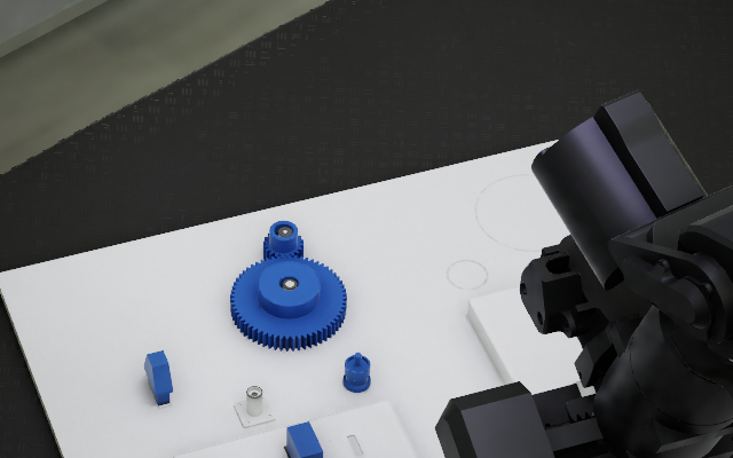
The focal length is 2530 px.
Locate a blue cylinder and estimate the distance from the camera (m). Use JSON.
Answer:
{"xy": [354, 378], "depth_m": 1.312}

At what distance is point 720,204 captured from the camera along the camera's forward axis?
1.015 metres

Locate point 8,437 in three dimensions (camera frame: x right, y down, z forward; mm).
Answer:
(-184, 107, 1298)

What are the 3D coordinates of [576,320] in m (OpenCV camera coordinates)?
(0.092, 0.040, 1.103)

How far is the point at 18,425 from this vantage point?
1.304m

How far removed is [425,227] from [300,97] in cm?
13.3

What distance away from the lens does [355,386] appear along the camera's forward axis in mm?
1317

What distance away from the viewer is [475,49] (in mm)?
1525

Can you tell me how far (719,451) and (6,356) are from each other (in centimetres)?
41.6

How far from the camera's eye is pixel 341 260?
1.387 meters

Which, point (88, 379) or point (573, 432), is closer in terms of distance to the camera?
point (573, 432)

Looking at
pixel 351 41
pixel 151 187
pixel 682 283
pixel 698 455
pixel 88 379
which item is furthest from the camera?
pixel 351 41

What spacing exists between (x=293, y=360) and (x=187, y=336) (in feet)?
0.193

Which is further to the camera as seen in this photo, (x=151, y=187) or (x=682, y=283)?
(x=151, y=187)

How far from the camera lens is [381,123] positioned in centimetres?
147.7

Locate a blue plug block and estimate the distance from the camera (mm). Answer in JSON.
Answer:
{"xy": [301, 440], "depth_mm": 1263}

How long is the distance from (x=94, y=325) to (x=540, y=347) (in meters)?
0.237

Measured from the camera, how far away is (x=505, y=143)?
1.467 metres

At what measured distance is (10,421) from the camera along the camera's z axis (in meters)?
1.306
